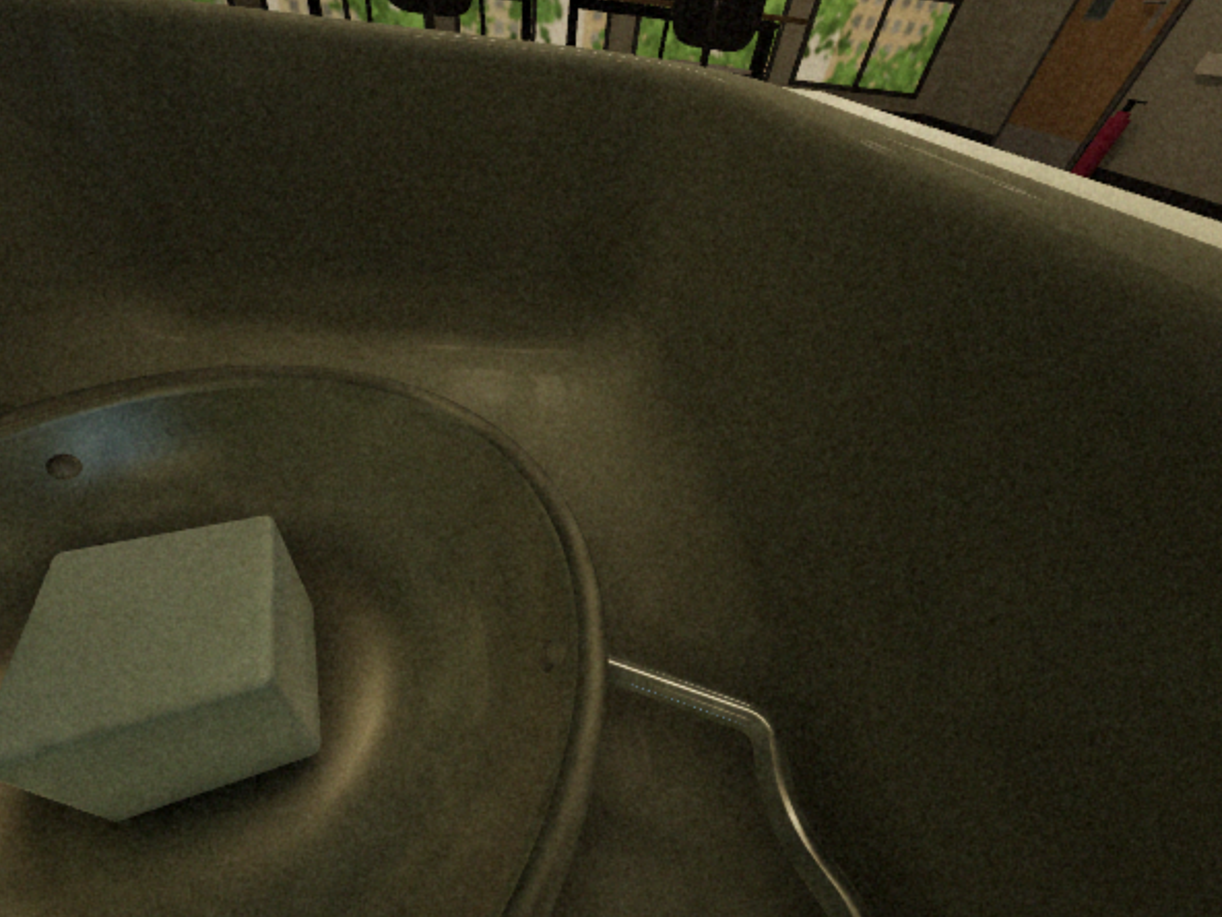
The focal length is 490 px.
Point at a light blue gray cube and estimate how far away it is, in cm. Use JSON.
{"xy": [162, 682], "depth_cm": 5.0}
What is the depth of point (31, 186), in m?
0.110
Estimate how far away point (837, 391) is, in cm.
6.3
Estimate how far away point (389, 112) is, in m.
0.120
